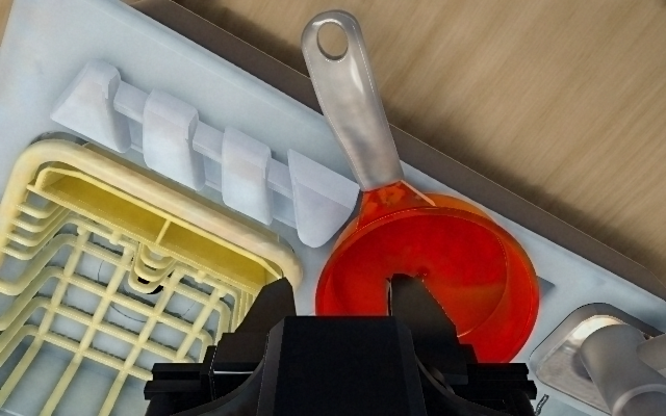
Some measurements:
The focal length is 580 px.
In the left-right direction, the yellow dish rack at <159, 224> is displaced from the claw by 3 inches to the left.
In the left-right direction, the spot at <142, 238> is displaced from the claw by 3 inches to the left.
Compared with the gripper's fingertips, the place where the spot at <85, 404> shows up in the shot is lower.
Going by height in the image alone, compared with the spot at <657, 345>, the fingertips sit higher.
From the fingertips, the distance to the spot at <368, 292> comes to 3 inches.
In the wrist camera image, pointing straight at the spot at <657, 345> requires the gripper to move down.
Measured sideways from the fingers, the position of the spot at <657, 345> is 6 inches to the right.
